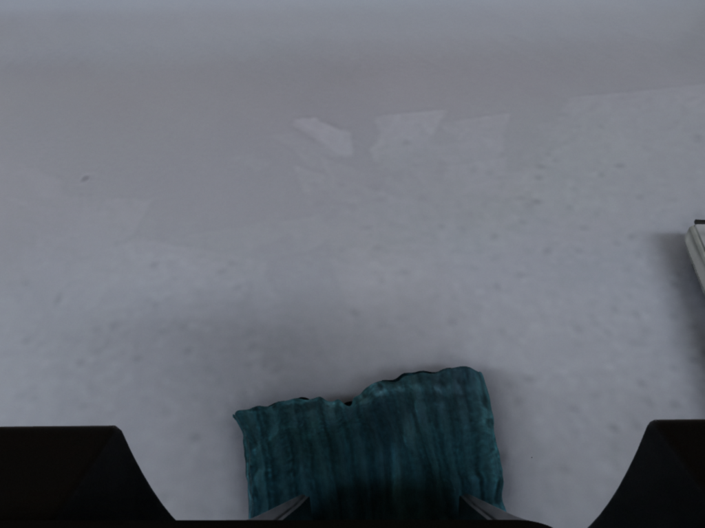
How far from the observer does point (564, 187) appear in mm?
276

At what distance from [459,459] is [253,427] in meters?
0.067

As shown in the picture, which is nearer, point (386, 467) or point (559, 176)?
point (386, 467)

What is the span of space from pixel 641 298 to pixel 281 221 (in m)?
0.164

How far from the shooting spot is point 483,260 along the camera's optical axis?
247 millimetres

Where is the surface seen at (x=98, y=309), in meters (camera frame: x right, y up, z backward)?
(-0.111, -0.020, -0.240)

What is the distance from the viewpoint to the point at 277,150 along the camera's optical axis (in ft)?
1.004

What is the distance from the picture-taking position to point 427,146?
0.990ft

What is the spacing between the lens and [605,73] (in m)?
0.340

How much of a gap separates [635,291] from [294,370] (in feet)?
0.480

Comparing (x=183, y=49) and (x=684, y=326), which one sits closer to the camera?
(x=684, y=326)

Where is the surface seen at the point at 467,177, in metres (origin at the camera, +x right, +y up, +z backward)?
(0.059, 0.045, -0.284)

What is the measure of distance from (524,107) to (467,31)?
9.4cm

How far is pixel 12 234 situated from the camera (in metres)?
0.273

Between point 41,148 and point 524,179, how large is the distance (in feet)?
0.889

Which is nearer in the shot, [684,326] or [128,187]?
[684,326]

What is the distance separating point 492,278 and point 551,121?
0.405ft

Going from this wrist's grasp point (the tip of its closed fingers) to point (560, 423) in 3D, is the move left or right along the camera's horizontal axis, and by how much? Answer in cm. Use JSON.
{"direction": "right", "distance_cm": 6.6}

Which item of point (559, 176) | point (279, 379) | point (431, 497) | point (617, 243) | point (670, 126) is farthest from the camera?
point (670, 126)

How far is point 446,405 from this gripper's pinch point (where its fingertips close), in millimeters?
39

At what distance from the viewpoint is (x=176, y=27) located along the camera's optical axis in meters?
0.406

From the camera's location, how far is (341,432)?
17.6 cm

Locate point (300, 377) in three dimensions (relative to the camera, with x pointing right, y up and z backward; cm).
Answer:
(-2.0, -4.4, -21.4)

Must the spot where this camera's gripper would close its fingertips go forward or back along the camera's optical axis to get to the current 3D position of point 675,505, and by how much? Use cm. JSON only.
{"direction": "back", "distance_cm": 10.7}

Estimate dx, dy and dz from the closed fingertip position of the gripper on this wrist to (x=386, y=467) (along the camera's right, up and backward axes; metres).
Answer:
(0.001, 0.006, -0.013)

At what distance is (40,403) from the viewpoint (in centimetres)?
21.2

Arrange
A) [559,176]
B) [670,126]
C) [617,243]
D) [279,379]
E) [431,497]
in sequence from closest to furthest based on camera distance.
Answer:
[431,497], [279,379], [617,243], [559,176], [670,126]
